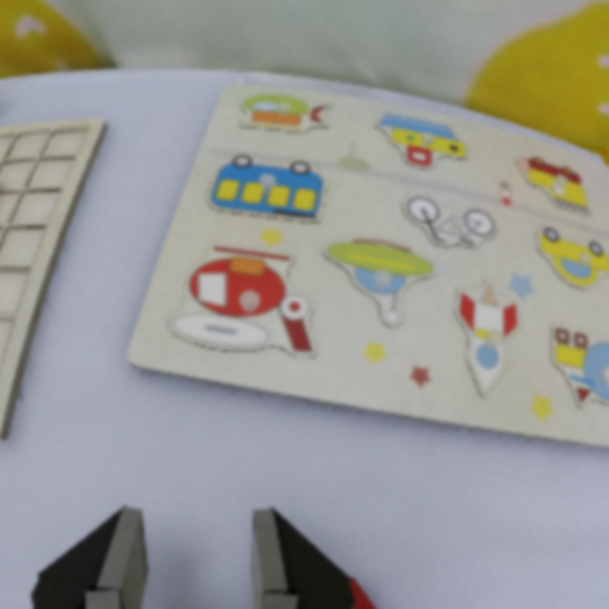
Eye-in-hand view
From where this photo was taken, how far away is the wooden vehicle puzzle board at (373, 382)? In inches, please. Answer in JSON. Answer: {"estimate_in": 7.8}
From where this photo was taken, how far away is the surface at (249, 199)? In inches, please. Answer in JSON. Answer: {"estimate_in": 9.5}
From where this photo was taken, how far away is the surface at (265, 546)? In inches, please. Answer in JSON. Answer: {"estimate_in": 4.3}
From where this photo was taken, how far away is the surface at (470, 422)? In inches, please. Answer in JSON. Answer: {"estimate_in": 7.7}
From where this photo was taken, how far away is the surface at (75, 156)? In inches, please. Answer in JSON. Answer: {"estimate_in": 9.8}
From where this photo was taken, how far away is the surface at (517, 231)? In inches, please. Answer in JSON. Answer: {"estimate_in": 10.2}
